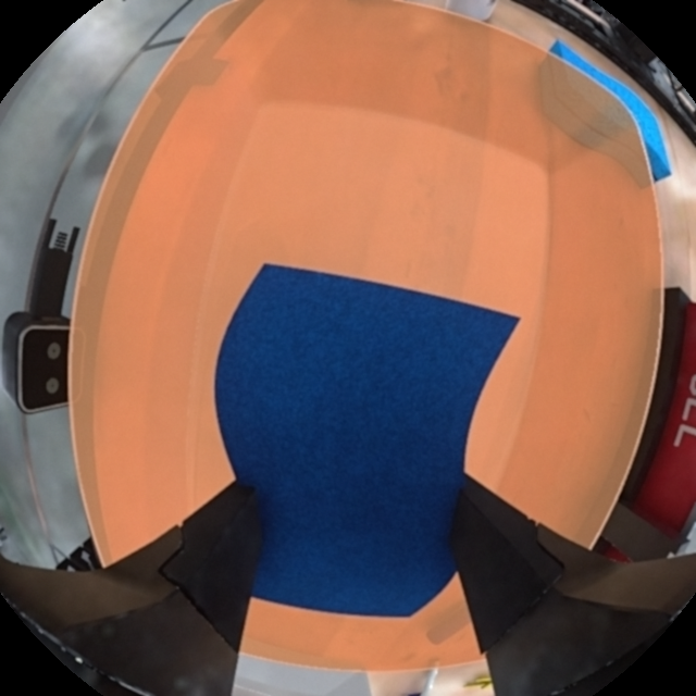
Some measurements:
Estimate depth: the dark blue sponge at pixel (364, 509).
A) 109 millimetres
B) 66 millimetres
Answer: B)
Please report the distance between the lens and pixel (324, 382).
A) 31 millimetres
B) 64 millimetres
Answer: B)
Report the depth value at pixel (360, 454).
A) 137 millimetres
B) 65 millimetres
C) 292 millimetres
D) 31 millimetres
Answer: B)
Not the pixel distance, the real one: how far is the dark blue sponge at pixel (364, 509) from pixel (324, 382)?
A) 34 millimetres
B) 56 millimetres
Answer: A)
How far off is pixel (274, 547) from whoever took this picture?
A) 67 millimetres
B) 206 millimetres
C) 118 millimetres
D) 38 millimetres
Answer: A)
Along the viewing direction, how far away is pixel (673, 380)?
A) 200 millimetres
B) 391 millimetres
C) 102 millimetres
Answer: C)
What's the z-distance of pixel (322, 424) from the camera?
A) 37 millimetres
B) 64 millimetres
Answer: B)
